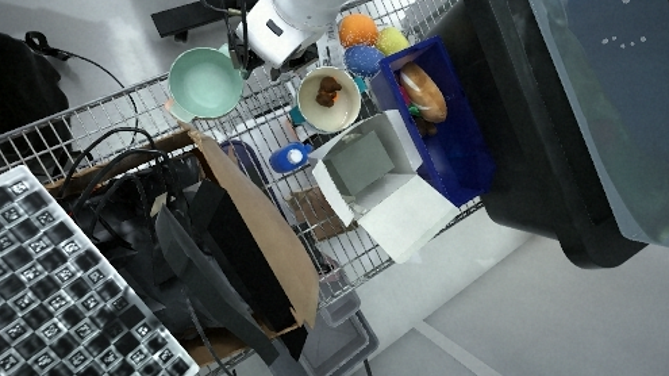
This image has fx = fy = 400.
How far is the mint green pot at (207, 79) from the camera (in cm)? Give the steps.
True size ≈ 12.1 cm
Edges: (199, 47), (209, 118)
Size in pixels = √((209 - 199)² + (118 - 47)²) = 72 px
Distance = focal length × true size / size in pixels = 400 × 12.1 / 72 = 67.2 cm
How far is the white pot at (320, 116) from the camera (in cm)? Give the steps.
True size ≈ 13.1 cm
Edges: (314, 132), (340, 70)
Size in pixels = √((340 - 314)² + (132 - 70)²) = 67 px
Distance = focal length × true size / size in pixels = 400 × 13.1 / 67 = 78.2 cm
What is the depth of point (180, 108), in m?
0.671
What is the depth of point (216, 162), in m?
0.572
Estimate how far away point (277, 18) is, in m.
0.474
